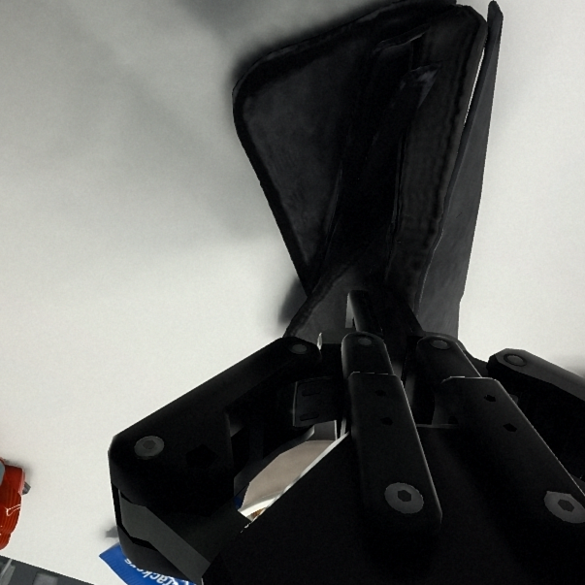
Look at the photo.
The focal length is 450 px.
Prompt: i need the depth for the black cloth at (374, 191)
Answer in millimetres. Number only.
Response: 190

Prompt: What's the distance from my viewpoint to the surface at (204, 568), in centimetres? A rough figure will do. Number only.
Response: 7

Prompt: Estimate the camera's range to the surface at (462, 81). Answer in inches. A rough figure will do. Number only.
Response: 6

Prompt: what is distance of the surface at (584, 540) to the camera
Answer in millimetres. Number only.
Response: 66

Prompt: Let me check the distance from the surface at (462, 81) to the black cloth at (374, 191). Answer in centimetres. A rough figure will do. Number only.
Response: 5

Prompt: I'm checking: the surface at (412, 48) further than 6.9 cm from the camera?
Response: Yes.

